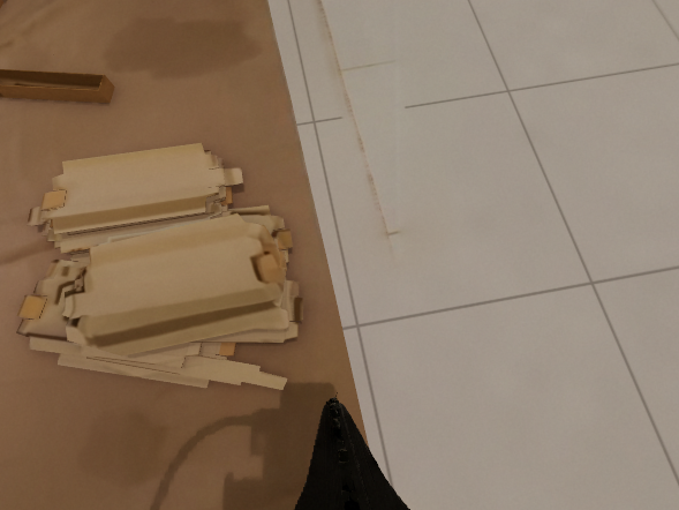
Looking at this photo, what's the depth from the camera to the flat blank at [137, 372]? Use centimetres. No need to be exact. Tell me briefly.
Somewhere near 20 centimetres.

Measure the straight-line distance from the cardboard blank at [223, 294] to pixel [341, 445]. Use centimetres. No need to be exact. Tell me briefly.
18 centimetres or so.

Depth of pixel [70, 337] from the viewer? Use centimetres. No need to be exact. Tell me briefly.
Somewhere near 18 centimetres.

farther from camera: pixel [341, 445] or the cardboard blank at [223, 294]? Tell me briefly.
Probably the cardboard blank at [223, 294].

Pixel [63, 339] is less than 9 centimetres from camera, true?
No

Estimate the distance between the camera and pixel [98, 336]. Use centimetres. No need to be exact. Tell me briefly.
18 centimetres.

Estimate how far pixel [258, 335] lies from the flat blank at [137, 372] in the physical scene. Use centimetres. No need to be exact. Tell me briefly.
roughly 11 centimetres

